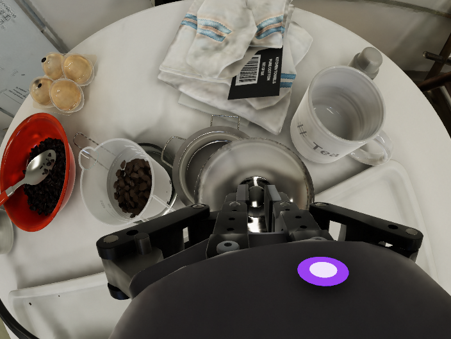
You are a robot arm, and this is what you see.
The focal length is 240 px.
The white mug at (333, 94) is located 6.9 inches from the end effector's fingertips.
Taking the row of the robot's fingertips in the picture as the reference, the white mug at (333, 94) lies above it.
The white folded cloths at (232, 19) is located 9.0 inches from the end effector's fingertips.
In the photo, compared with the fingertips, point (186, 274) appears lower.
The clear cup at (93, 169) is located 6.9 inches from the end effector's fingertips.
